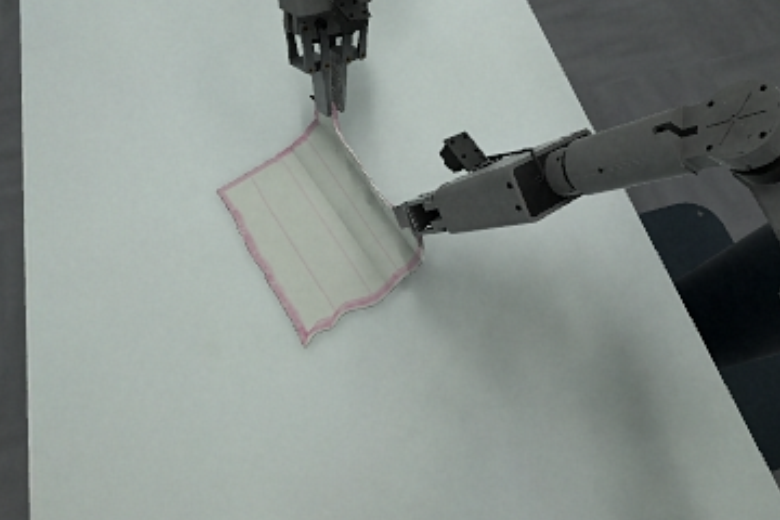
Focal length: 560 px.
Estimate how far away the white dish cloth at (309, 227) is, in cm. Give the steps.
True span ~ 17.0 cm
Edge pixels: (255, 263), (374, 185)
Apparent span = sqrt((374 - 255)**2 + (263 - 185)**2) = 142 px
Distance from the camera = focal length * true span / apparent span = 560 * 17.0 / 142 = 67.0 cm
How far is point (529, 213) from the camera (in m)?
0.385
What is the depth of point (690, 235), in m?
1.208
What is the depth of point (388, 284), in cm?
64.4
